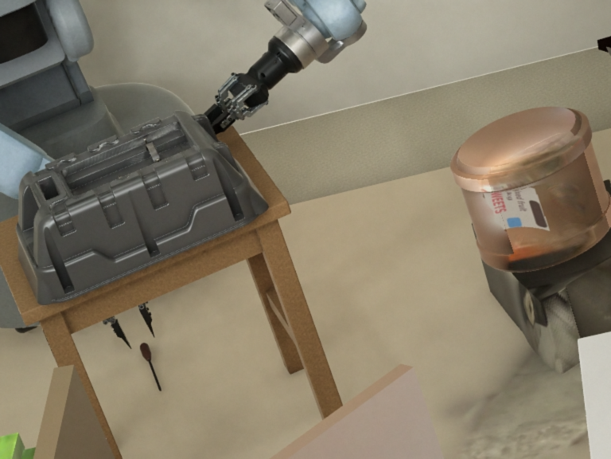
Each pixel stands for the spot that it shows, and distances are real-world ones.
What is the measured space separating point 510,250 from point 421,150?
0.848 metres

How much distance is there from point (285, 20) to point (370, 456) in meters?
1.566

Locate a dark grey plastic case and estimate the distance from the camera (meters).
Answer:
(138,220), 3.394 meters

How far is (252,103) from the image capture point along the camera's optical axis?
363.6 centimetres

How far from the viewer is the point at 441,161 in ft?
14.421

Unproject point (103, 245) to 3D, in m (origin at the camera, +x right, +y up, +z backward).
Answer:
(-0.302, -0.024, -3.391)

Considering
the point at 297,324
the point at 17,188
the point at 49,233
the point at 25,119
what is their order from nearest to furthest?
the point at 49,233, the point at 297,324, the point at 17,188, the point at 25,119

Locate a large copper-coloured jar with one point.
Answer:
(554,187)

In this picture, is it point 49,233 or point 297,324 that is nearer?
point 49,233

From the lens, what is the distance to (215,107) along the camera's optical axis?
3663 millimetres

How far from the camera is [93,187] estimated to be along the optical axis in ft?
11.350

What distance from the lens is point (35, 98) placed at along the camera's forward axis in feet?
13.951

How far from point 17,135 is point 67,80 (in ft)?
0.997

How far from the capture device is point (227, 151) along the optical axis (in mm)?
3421

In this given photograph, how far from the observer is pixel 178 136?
3.493 metres

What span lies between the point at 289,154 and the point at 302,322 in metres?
1.072

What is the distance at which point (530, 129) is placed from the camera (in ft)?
11.905

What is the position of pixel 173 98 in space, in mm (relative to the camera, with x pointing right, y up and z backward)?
(-258, 255, -4412)

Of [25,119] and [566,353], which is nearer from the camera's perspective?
[566,353]
